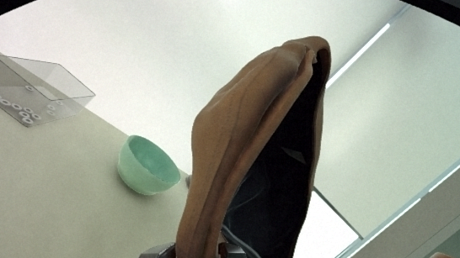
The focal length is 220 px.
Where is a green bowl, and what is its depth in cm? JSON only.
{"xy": [147, 155], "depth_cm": 47.5}
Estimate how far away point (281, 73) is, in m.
0.085
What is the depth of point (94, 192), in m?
0.320
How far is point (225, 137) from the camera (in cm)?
7.0
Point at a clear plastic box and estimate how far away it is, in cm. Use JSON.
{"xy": [20, 90], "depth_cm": 30.1}
